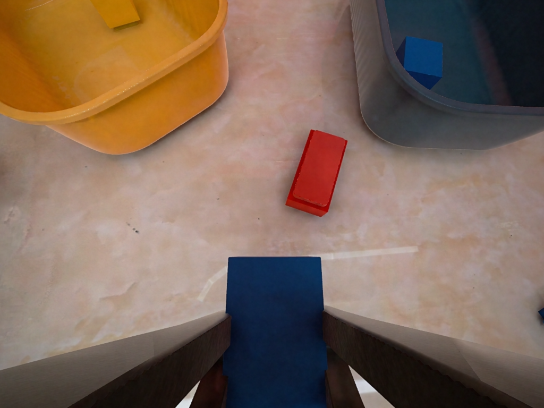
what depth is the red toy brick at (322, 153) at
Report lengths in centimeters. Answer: About 15.3 centimeters
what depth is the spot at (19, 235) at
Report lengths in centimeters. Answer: About 15.7 centimeters
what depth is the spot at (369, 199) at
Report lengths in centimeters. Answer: About 17.0 centimeters
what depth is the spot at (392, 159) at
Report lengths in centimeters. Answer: About 18.0 centimeters
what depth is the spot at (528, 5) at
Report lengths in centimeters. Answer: About 17.8 centimeters
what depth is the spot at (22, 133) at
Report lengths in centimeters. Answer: About 18.0 centimeters
